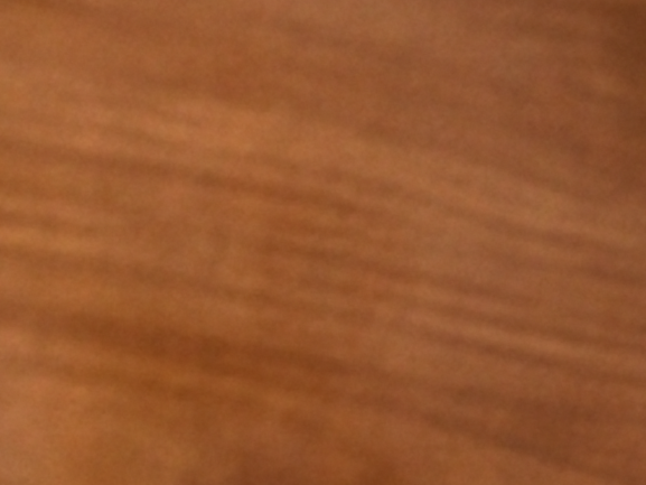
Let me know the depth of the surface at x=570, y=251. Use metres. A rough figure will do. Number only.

0.18

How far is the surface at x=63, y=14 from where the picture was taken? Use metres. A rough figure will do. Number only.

0.14

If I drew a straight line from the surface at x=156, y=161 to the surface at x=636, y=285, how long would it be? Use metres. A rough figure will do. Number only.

0.11

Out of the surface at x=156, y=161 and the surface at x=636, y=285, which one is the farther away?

surface at x=636, y=285

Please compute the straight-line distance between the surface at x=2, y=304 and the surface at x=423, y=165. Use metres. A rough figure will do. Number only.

0.08

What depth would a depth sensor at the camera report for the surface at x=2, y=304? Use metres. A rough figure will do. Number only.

0.15

